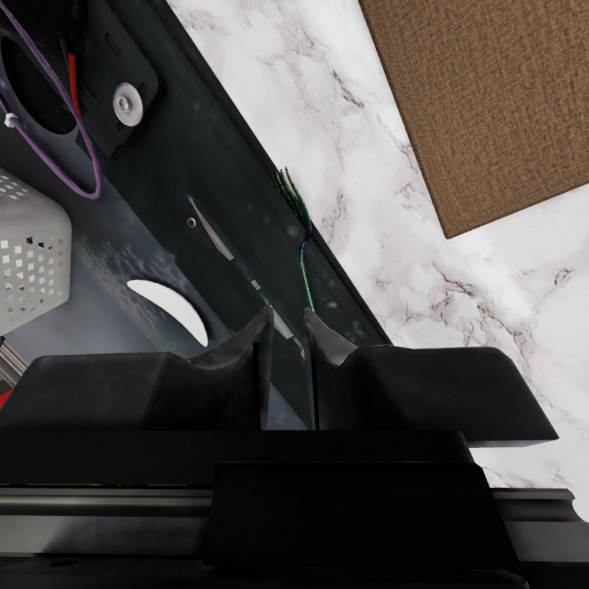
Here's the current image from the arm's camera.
Robot, how far are your fingertips from the white crescent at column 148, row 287?
0.197 m.
Measure the sideways offset of the rainbow fork at column 307, row 218 from the jaws.
0.017 m to the right.
Would a 0.2 m advance of the TCP along its approach vector fall short of the rainbow fork at column 307, row 218? Answer yes or no.
no
Give the distance from the end effector fingertips to the spot at column 357, row 6.
About 0.186 m straight-line.
fingertips to the spot at column 222, row 8, forward component along the approach axis only?
Approximately 0.176 m.
Is the spot at column 54, row 301 positioned to the left or right of the gripper in this frame?
Left for the spot at column 54, row 301.
Side offset from my fingertips to the spot at column 222, row 8?
0.044 m to the left, more or less.
